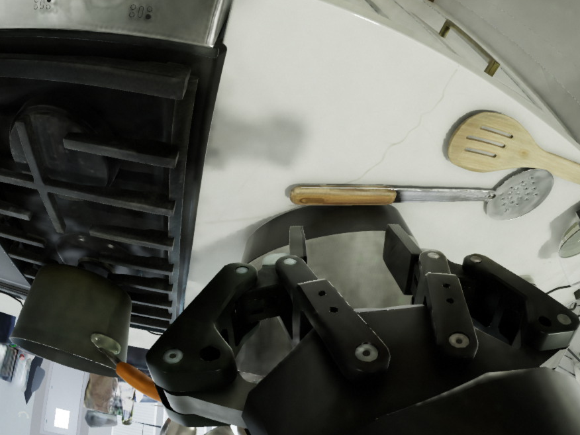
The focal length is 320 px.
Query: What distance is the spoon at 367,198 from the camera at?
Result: 27.9 cm
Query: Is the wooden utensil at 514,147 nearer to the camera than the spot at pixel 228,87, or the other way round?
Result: the spot at pixel 228,87
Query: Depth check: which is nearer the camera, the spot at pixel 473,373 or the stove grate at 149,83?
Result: the spot at pixel 473,373
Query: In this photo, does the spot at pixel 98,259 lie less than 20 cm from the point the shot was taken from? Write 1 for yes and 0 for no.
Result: 0
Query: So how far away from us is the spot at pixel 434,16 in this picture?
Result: 53.8 cm
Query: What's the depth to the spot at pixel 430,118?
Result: 22.3 cm
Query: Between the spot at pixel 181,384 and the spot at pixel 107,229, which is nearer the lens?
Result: the spot at pixel 181,384
